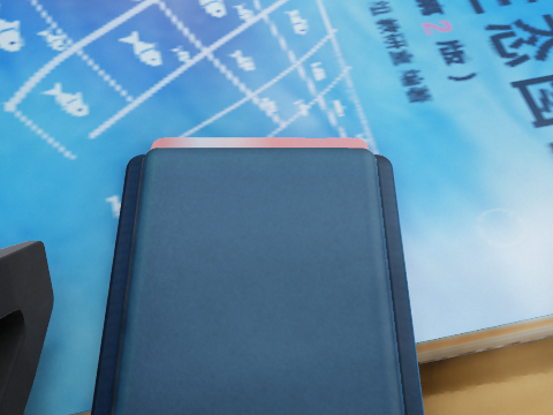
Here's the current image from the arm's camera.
Is it the case that pixel <507, 287> is closer to the camera than pixel <290, 31>? Answer yes or no.
Answer: Yes
How far from pixel <528, 384> is pixel <431, 390> (centimetres)?
Answer: 2.2
Can you tell how far pixel <432, 227> is from the camera (centimetres)?
Answer: 15.6
Distance of pixel <523, 21> from the lens (centimetres)?
Answer: 19.3
What's the distance to pixel <431, 390> from the camera position (centimetres)?
Answer: 15.0
Any idea how far pixel <507, 287> is from pixel <290, 31> (centimetres)?
Answer: 9.3
